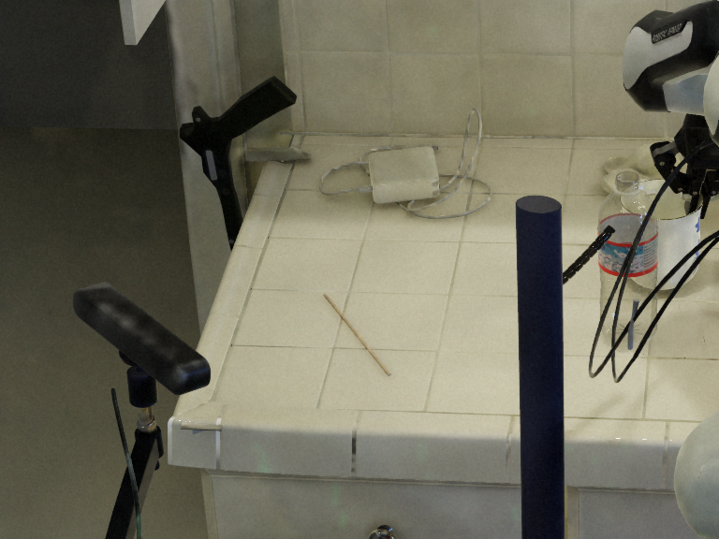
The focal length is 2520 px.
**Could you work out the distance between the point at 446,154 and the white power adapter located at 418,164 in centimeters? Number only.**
9

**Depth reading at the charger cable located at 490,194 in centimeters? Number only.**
294

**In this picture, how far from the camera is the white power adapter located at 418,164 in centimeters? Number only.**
295

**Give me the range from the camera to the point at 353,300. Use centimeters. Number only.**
277

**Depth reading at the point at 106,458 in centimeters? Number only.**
411

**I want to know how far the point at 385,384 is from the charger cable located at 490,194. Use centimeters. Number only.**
39

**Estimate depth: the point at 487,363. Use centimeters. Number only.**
265

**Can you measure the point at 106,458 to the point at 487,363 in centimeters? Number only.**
157

